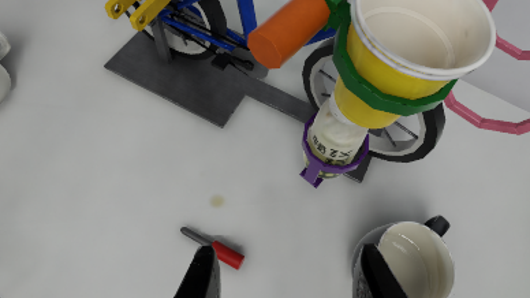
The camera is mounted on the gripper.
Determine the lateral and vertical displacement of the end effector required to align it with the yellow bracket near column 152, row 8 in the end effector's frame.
The offset is 124 mm to the left and 11 mm up.
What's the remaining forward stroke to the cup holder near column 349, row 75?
Still 109 mm.
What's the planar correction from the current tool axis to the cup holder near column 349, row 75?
The sideways and vertical offset from the gripper's axis to the cup holder near column 349, row 75 is 37 mm to the right and 16 mm up.
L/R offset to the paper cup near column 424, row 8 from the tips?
Around 86 mm to the right.
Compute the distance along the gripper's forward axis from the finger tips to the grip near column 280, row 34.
Still 114 mm.
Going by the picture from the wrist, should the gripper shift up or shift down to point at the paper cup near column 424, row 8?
Should be up.
